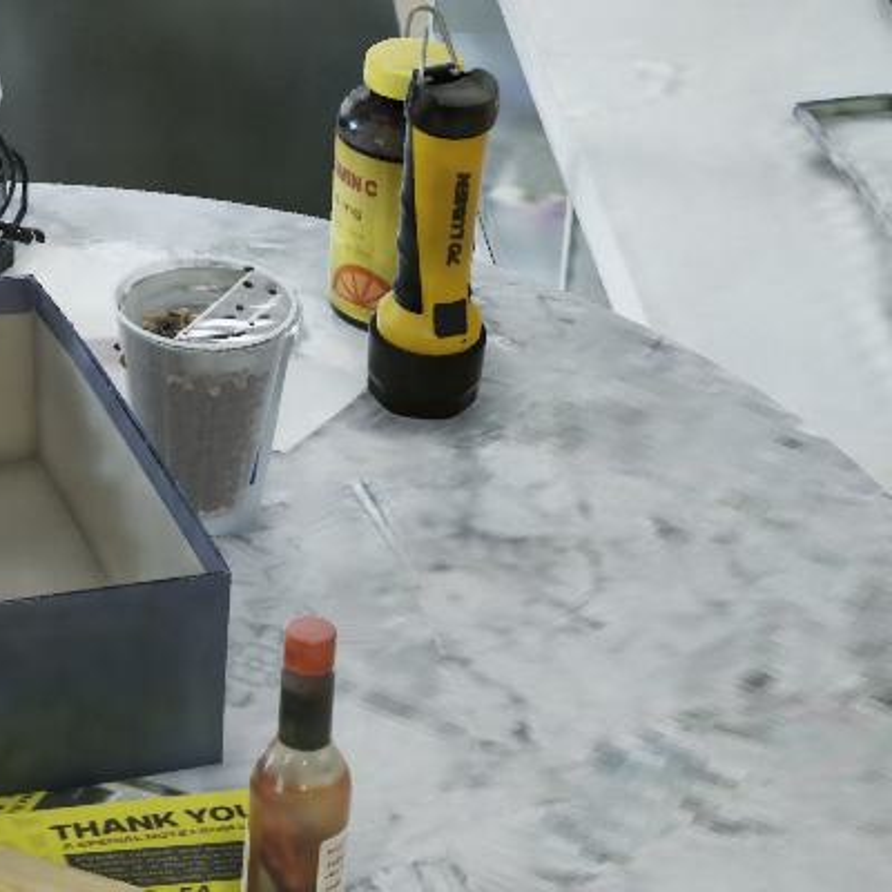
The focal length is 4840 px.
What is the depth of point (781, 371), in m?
3.059
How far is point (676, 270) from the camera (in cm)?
316.6
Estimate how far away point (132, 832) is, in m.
2.364
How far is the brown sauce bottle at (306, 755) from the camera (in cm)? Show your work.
True size ≈ 3.9 cm
Edge pixels: (261, 752), (345, 758)
Size in the image = √((345 - 261)² + (758 - 752)²) = 84 px
Distance from the camera = focal length · true size / size in the image = 4840 · 3.9 / 84 = 224.7 cm
